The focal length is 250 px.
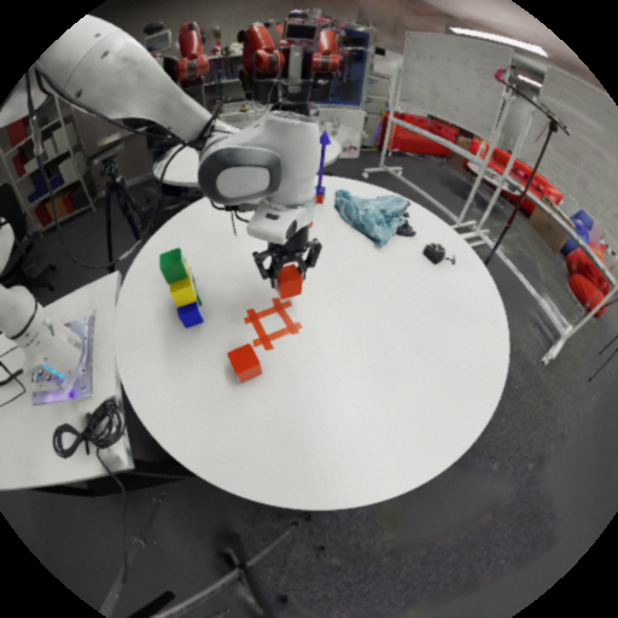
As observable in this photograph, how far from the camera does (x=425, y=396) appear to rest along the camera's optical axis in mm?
471

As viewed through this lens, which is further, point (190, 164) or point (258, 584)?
point (190, 164)

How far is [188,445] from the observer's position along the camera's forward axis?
0.388 meters

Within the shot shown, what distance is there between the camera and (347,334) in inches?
21.86

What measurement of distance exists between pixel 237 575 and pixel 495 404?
74.3cm

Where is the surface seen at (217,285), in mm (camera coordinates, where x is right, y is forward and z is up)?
(-234, 624, 61)

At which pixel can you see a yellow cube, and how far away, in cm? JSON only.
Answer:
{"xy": [185, 290], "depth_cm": 48.7}

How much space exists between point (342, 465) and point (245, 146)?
0.516 meters

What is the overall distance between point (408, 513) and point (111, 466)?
1168 mm

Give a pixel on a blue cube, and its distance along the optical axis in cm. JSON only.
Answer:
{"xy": [192, 313], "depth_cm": 51.3}

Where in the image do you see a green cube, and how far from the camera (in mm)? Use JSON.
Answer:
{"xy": [173, 258], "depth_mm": 463}

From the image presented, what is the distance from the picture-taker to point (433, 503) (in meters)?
0.853

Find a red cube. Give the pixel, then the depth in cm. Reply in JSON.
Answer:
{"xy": [289, 289], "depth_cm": 53.1}

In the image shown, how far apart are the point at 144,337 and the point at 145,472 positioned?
40.4 centimetres

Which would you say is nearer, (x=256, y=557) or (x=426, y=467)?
(x=426, y=467)

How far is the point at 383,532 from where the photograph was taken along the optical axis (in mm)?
785

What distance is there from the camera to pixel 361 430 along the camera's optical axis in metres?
0.430

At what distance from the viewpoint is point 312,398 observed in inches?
18.30

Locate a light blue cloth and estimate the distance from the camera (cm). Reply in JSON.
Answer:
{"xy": [378, 228], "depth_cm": 74.9}

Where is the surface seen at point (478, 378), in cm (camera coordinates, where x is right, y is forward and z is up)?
(40.2, 49.5, -16.4)

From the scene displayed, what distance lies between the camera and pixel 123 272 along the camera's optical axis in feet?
5.381

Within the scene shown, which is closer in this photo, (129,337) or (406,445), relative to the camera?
(406,445)
